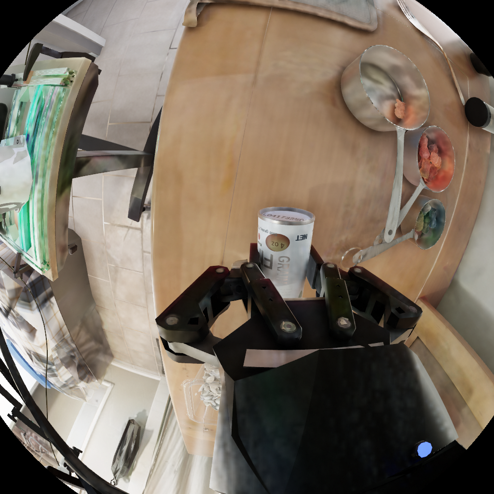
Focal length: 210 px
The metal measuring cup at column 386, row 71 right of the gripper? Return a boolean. True
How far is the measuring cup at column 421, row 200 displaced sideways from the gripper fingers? 163 mm to the right
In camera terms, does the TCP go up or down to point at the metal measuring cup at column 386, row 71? Up
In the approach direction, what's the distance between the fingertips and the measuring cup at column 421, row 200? 15 mm
